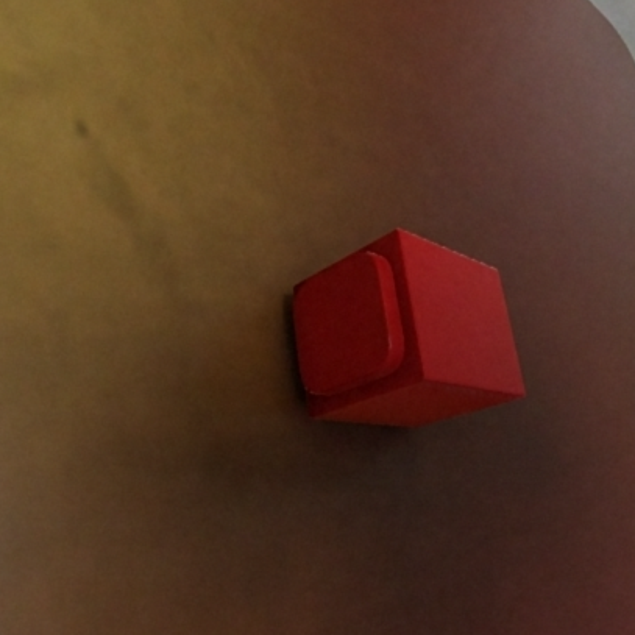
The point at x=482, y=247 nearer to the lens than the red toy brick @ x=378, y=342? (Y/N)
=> N.
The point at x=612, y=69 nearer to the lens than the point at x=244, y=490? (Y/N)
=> N.
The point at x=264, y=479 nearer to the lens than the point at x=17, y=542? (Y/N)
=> N.
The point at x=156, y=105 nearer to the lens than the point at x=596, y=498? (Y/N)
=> Y.
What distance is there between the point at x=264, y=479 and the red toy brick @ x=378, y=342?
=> 3.5 centimetres.
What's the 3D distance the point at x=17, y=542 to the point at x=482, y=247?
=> 18.0 centimetres.
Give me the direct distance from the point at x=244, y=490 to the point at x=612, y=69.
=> 45.7 centimetres.
